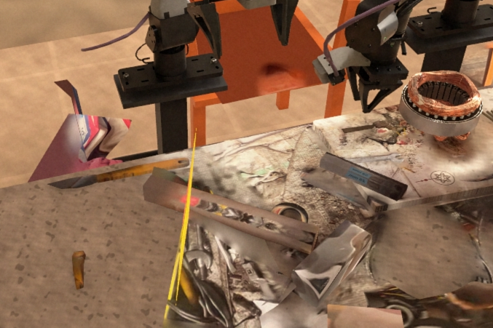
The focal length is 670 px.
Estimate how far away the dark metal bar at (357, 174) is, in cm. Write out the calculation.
Real span ≈ 14.3 cm
Edge pixels: (320, 159), (405, 194)
Span in the image = √((405 - 320)² + (194 - 159)²) = 92 px
Depth = focal length × real span / span in the image = 670 × 14.3 / 92 = 104.1 cm
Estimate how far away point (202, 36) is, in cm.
222.6
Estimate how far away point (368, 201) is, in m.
1.083
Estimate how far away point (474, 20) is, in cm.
138.1
